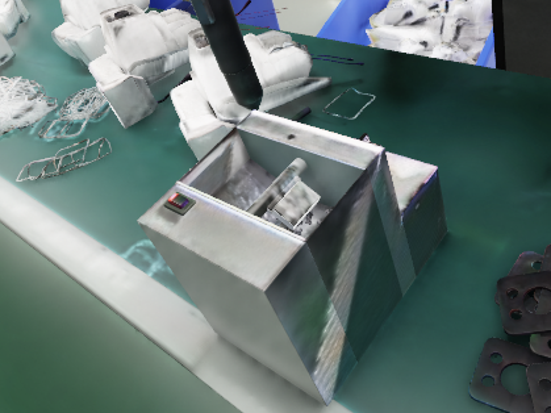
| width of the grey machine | 20.0 centimetres |
